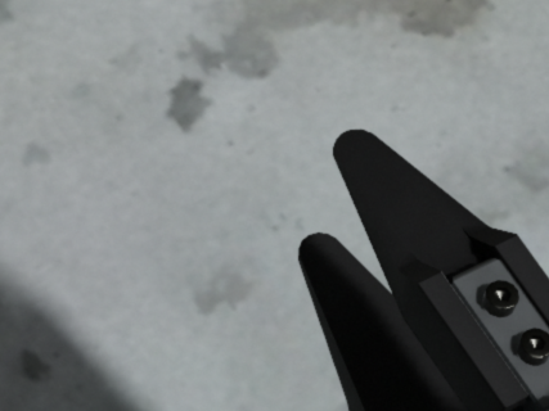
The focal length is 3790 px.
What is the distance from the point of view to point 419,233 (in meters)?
0.630

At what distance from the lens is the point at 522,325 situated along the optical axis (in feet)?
2.026

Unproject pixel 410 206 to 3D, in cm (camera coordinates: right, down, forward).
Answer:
(2.3, 0.0, 63.4)

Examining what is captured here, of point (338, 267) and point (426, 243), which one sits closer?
point (426, 243)

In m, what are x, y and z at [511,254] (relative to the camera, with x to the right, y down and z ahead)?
(0.039, 0.008, 0.623)

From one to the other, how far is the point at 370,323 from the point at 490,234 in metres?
0.048

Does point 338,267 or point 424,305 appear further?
point 338,267

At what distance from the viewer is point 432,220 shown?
63.2cm

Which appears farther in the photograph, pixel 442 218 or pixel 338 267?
pixel 338 267

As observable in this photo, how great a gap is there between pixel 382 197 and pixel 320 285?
42mm

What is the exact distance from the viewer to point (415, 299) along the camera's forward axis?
621 mm

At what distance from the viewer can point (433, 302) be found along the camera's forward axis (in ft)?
2.024

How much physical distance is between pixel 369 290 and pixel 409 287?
0.051 meters

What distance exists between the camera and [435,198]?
63.5cm

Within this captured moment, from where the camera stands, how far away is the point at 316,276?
0.673 meters

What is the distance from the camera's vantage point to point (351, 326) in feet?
2.194

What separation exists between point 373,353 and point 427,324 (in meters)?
0.046

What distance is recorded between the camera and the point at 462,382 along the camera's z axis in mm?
620

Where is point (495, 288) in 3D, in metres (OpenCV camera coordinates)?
(0.036, 0.013, 0.617)
